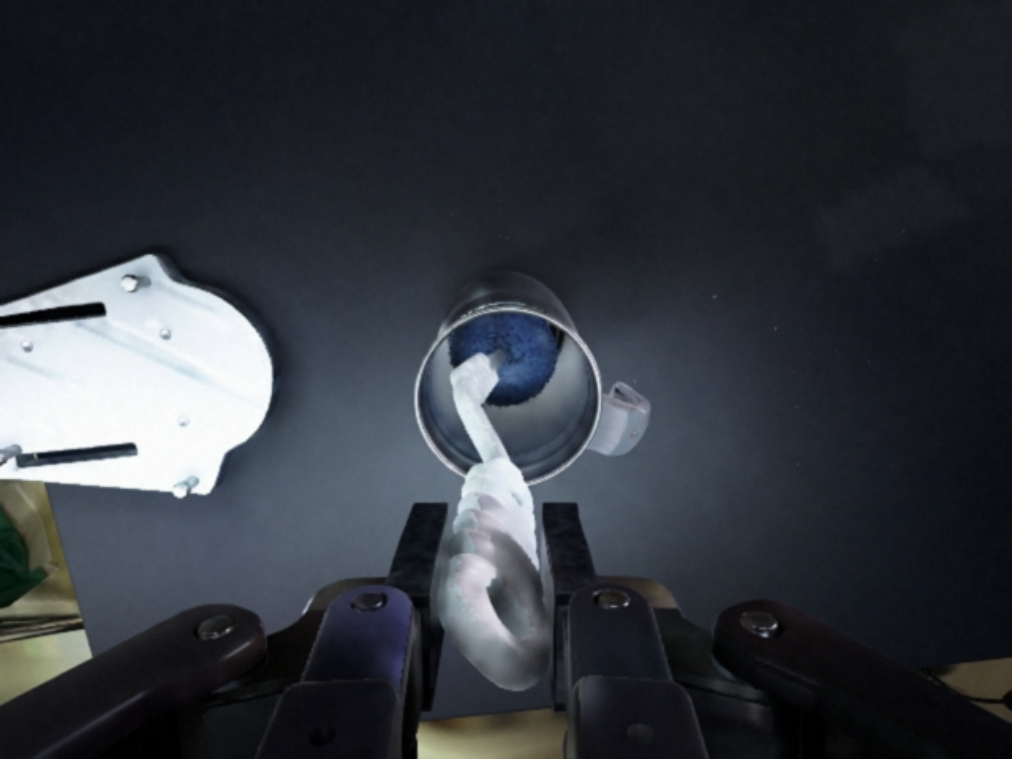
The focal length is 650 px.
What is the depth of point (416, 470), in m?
0.53
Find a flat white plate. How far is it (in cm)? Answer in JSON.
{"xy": [160, 375], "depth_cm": 49.4}
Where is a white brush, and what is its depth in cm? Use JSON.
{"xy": [483, 571], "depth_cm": 10.7}
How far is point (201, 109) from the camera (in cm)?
47.6
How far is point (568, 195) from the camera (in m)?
0.49
